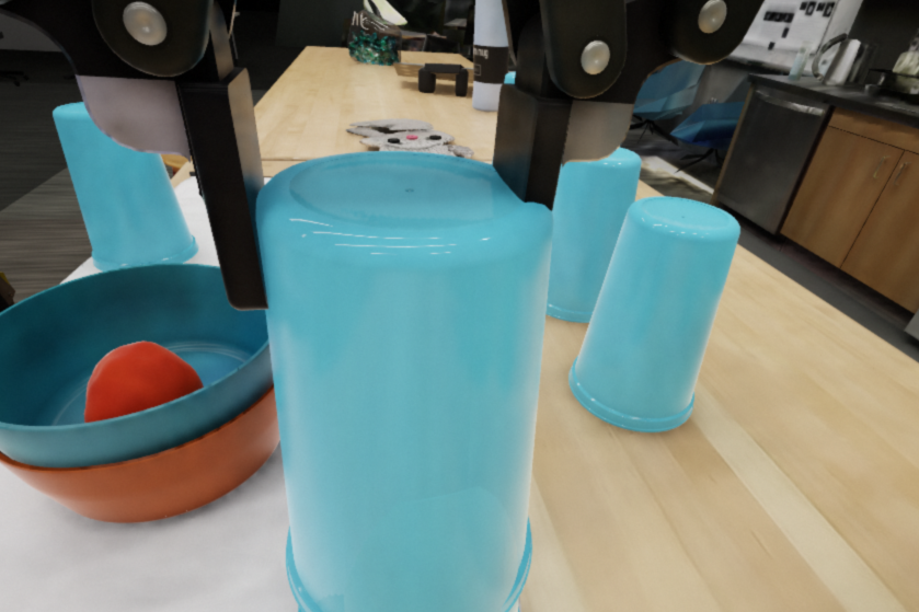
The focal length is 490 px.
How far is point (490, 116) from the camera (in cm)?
99.5
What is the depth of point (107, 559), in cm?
19.8
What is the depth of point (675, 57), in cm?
8.3
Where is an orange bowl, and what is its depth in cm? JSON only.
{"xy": [137, 495], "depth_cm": 19.1}
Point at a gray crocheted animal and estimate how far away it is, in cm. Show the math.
Pixel: (428, 138)
Endpoints: (346, 130), (454, 140)
Size in pixels = √((454 - 346)² + (140 - 130)²) = 108 px
Real size ≈ 18.0 cm
Distance = focal length × real size / size in pixels = 490 × 18.0 / 108 = 81.7 cm
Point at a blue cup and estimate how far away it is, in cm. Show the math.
Pixel: (642, 279)
Endpoints: (621, 427), (682, 198)
Size in pixels = √((682 - 621)² + (427 - 198)²) = 237 px
Real size ≈ 12.8 cm
Distance = focal length × real size / size in pixels = 490 × 12.8 / 237 = 26.5 cm
